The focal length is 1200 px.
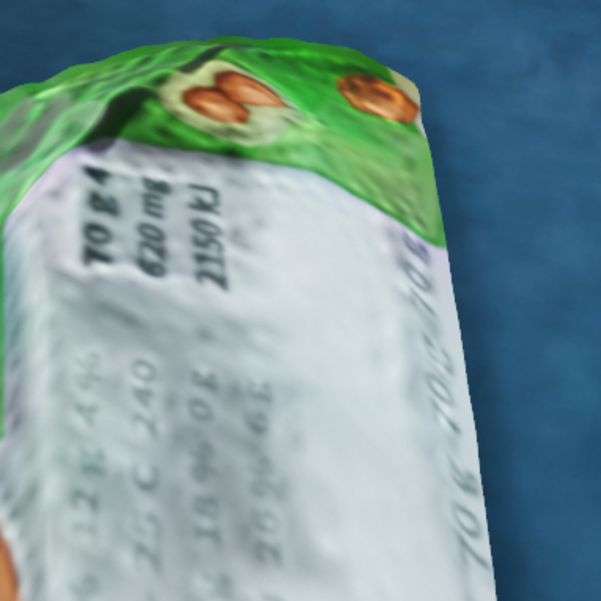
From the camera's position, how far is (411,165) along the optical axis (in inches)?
8.27

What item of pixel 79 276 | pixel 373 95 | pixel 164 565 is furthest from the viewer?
pixel 373 95

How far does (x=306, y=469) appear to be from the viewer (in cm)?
14.6

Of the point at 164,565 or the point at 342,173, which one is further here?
the point at 342,173

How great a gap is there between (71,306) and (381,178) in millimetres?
67

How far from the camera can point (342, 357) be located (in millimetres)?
161

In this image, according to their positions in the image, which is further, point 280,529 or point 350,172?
point 350,172

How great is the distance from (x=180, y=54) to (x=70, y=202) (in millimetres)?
54

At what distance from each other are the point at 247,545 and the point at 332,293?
0.045 meters

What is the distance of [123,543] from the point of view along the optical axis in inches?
5.20

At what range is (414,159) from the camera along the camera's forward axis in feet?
0.695

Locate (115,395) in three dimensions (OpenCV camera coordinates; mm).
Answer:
(-22, 12, 144)

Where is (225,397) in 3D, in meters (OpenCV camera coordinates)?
(-0.009, 0.012, 0.149)

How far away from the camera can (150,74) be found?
197 millimetres

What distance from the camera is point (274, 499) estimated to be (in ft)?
0.465

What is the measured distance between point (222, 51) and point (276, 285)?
6.2cm

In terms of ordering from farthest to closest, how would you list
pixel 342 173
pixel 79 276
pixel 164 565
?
pixel 342 173, pixel 79 276, pixel 164 565

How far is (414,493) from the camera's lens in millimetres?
156

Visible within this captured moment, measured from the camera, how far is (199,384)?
149mm

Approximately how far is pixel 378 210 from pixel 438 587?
0.065 m

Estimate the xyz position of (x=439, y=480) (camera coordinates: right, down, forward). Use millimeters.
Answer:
(19, 24, 162)

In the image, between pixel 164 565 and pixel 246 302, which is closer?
pixel 164 565
